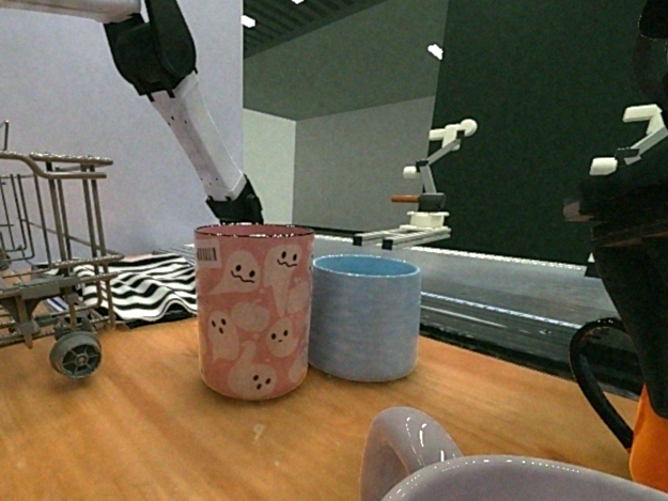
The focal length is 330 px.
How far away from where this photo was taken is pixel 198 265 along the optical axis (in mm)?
207

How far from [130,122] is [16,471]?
0.781 m

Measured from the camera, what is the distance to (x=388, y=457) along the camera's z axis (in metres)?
0.111

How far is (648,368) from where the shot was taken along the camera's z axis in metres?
0.175

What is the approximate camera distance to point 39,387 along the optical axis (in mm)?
191

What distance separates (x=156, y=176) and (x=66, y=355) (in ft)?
2.262

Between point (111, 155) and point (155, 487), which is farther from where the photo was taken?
point (111, 155)

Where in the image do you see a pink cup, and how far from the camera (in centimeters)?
(235, 343), 20.2 centimeters

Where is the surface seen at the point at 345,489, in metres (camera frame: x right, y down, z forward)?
(0.002, 0.121, 0.159)

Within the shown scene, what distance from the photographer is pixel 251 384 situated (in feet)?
0.682

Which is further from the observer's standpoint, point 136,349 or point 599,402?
point 136,349

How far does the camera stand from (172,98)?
42.5 centimetres

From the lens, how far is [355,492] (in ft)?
0.520

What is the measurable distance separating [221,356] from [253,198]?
1.381 ft

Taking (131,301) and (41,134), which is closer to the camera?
(131,301)

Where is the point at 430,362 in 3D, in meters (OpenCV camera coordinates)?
(0.076, 0.103, 0.312)

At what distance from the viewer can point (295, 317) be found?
0.219 m

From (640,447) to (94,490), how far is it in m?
0.266
